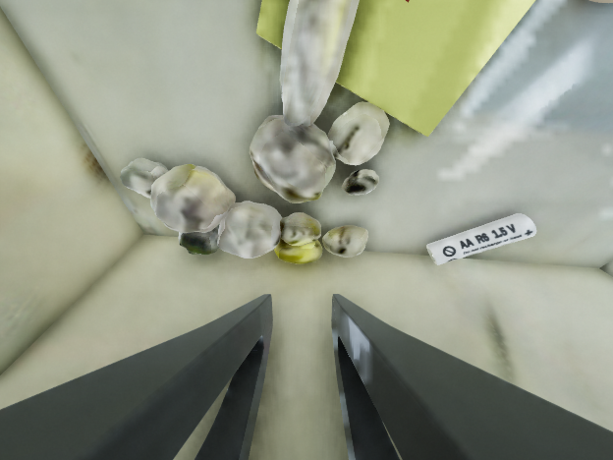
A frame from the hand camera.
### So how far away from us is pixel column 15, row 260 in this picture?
7.1 cm from the camera.

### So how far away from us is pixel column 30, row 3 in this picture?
6.4 cm from the camera.

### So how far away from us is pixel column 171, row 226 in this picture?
9.1 cm from the camera.

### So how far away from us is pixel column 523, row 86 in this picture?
7.3 cm from the camera.

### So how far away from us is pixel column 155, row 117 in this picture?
8.4 cm from the camera.

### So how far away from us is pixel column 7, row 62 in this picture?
6.7 cm from the camera.

